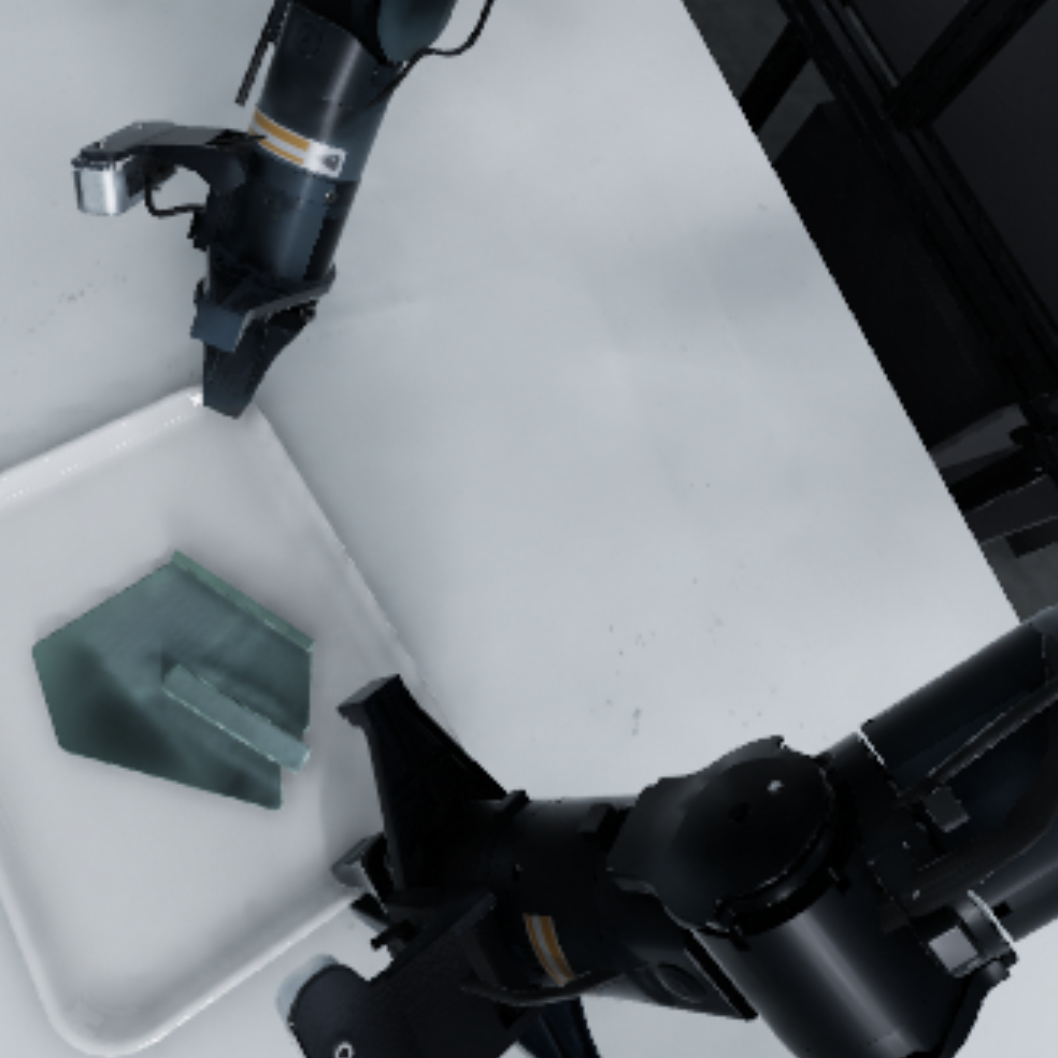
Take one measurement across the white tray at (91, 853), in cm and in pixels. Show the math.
Physical size ≈ 26.2 cm
Edges: (56, 445), (286, 950)
Size in the image = √((286 − 56)² + (950 − 445)²) = 555 px
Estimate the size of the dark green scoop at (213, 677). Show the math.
Physical size ≈ 12.6 cm
Edges: (51, 632), (309, 704)
Size in the image = √((309 − 51)² + (704 − 632)²) = 268 px
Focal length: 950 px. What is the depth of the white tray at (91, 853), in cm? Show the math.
Depth = focal length × physical size / size in the image = 950 × 26.2 / 555 = 44.8 cm
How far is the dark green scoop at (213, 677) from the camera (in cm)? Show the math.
Depth = focal length × physical size / size in the image = 950 × 12.6 / 268 = 44.7 cm
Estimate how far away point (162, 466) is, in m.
0.497
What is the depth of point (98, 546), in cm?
47.3
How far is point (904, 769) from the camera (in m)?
0.228
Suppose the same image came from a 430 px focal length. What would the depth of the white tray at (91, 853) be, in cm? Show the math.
Depth = focal length × physical size / size in the image = 430 × 26.2 / 555 = 20.3 cm
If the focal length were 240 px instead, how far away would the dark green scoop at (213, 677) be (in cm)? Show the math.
Depth = focal length × physical size / size in the image = 240 × 12.6 / 268 = 11.3 cm
